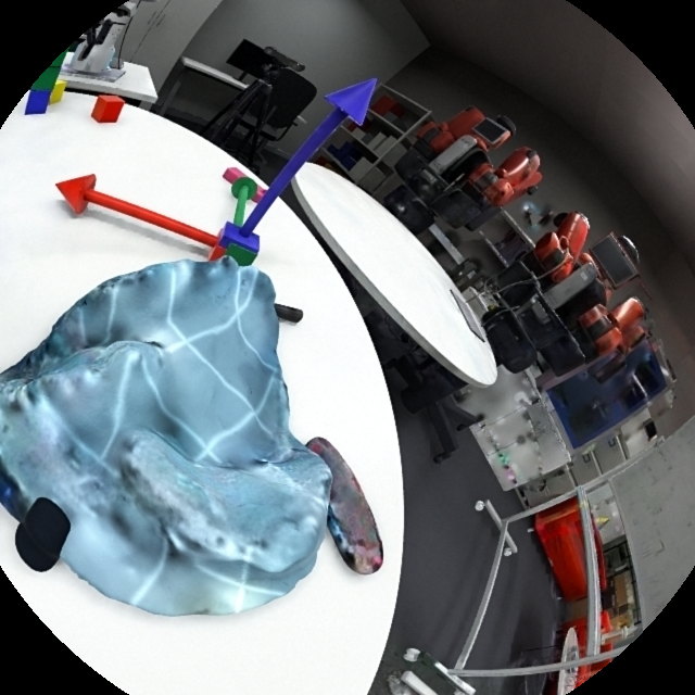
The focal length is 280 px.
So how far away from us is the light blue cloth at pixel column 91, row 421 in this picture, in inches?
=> about 4.4 inches
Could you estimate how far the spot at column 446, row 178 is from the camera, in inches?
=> about 59.3 inches
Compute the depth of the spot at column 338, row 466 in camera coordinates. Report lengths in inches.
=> about 10.2 inches
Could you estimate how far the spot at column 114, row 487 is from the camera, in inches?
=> about 4.2 inches
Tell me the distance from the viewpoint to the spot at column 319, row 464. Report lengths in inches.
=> about 7.7 inches
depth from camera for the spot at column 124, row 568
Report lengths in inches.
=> about 3.4 inches
